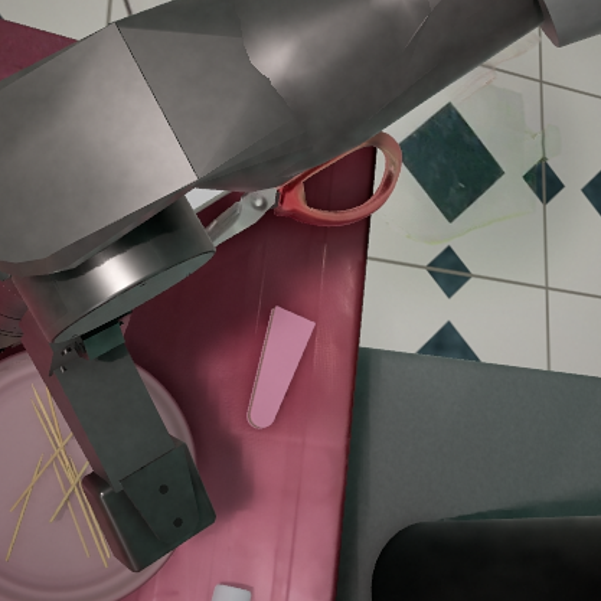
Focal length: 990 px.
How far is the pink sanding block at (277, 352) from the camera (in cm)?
66.0
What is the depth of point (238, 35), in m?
0.300
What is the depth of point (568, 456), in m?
1.092
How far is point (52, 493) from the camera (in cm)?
58.2
